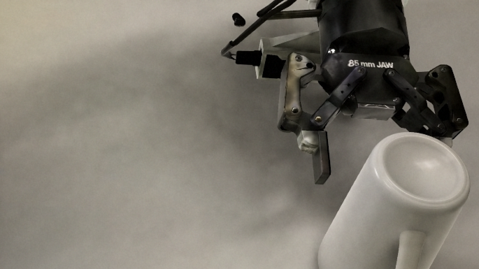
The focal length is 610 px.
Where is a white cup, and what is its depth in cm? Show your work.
Pixel: (401, 167)
Opposite edges: (341, 204), (438, 252)
Apparent span = sqrt((438 - 341)^2 + (252 - 204)^2) = 108 px
Actual span: about 7.5 cm
Distance from the camera = focal length * actual span / apparent span = 610 * 7.5 / 108 = 42.4 cm
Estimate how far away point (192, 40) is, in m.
0.648
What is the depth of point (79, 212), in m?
0.491
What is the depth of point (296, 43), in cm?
57.3
